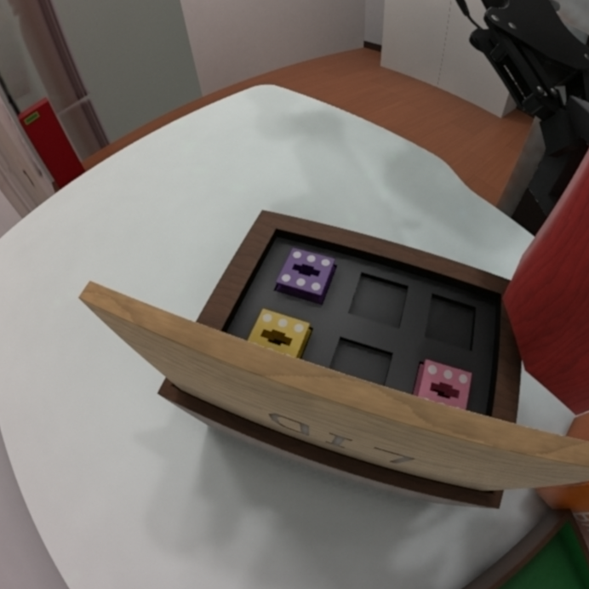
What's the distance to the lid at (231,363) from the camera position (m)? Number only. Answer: 0.063
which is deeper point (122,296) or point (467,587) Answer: point (467,587)
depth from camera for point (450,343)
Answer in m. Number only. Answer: 0.159
